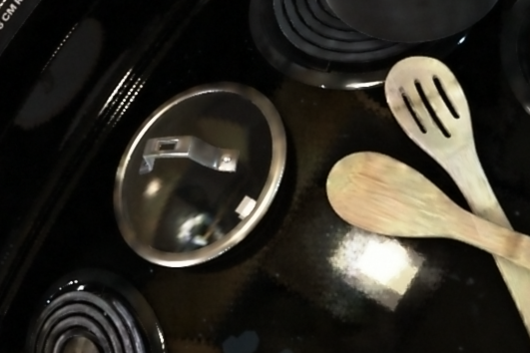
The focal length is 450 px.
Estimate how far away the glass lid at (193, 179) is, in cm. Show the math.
Real span ≈ 17.5 cm
Opposite edges: (128, 245), (271, 102)
Apparent span = sqrt((271 - 128)^2 + (245 - 102)^2) = 202 px
Depth = focal length * real span / apparent span = 450 * 17.5 / 202 = 39.0 cm
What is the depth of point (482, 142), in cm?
33.8
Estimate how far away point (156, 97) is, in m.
0.440
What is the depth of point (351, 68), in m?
0.433
